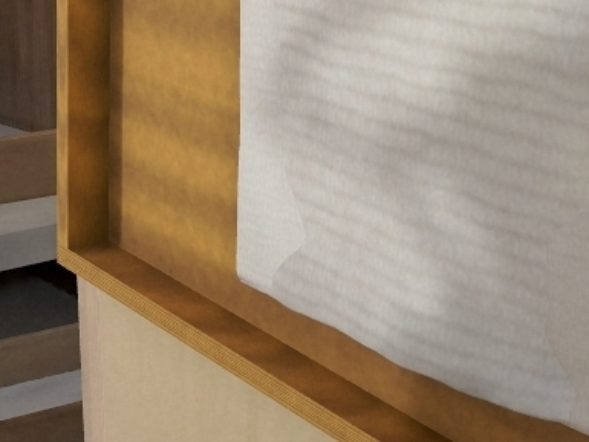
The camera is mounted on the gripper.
What is the depth separation between the spot at <551, 425> and the spot at <240, 172>, the farther of the two in inches? No need to be exact. Just the number. 3
Tell me how far into the scene the wooden tray near <74, 23> sits, measured from the camera. Give it in inches. No need to be exact. Just the number. 19
depth of the spot at <165, 17>
Give it in inches. No need to be exact. Just the number. 19
In this image, which is closer: the spot at <419, 262> or the spot at <218, 182>? spot at <419, 262>
